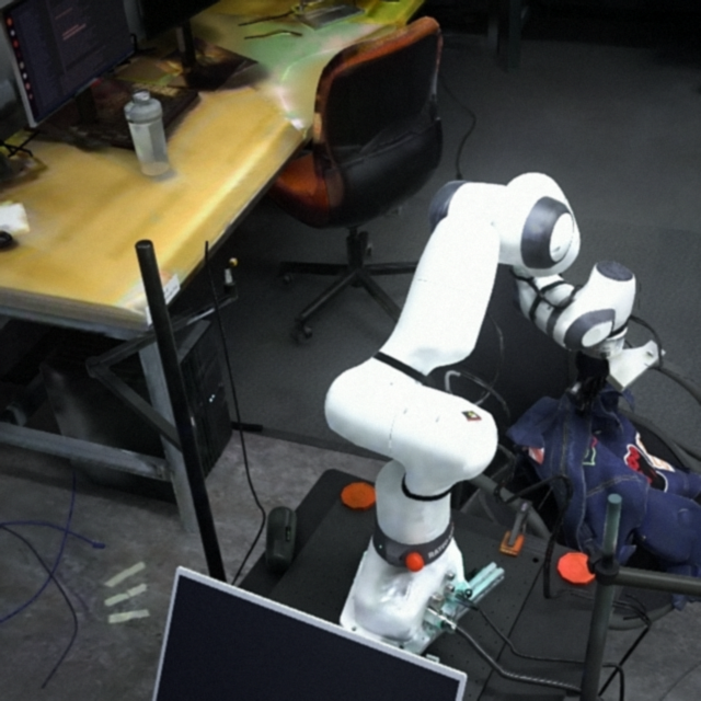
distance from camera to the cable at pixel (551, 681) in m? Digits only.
1.45
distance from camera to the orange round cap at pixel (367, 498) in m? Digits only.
1.78
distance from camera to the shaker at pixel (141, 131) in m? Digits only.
2.72
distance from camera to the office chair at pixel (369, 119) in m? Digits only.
2.90
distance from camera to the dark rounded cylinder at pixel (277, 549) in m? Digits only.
1.67
